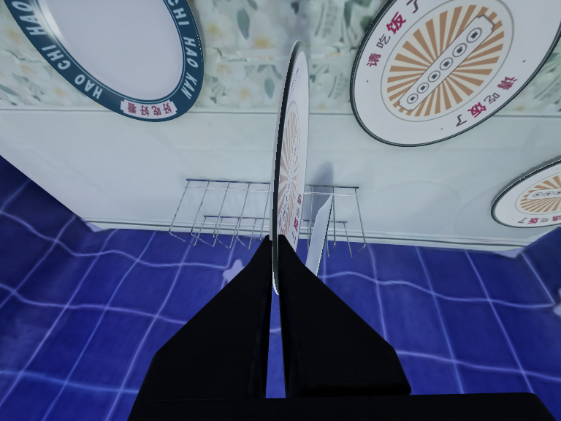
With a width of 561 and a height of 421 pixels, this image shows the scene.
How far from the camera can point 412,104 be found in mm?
260

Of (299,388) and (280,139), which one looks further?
(280,139)

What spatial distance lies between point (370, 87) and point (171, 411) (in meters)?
0.294

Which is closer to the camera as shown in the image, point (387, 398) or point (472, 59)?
point (387, 398)

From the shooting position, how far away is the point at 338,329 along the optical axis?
49 millimetres

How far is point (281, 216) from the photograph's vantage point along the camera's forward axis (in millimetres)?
157

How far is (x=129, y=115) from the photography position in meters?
0.287

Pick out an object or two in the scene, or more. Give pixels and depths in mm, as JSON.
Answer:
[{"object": "orange sunburst plate", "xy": [292, 118], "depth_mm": 163}]

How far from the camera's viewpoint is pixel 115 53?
0.245 metres

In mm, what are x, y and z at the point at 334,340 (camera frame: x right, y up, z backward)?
(11, -27, -46)

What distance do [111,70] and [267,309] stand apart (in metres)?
0.325

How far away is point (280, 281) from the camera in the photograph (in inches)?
4.03

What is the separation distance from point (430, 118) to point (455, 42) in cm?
7.7

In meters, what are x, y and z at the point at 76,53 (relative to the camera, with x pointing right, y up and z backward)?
(-0.226, 0.174, -0.246)

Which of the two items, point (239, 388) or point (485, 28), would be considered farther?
point (485, 28)

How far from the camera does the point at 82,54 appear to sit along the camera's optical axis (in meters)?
0.248

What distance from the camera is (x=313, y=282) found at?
6.8cm

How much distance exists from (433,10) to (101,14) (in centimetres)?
31.2
